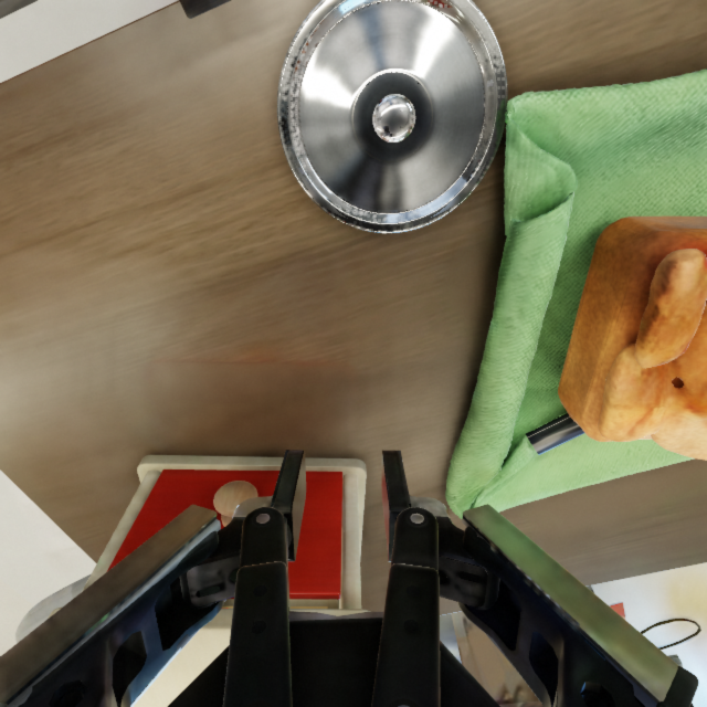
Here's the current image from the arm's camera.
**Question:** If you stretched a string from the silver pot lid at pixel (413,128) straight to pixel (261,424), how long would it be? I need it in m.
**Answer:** approximately 0.185m

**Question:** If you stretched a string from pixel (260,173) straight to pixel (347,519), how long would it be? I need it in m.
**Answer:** approximately 0.189m

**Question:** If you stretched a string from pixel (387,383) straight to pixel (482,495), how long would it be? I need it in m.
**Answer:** approximately 0.103m

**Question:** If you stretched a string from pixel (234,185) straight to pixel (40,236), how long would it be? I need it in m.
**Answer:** approximately 0.101m

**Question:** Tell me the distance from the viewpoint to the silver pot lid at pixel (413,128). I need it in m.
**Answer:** approximately 0.186m

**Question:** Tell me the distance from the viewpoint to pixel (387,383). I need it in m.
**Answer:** approximately 0.256m

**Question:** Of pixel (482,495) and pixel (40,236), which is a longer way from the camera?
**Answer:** pixel (482,495)

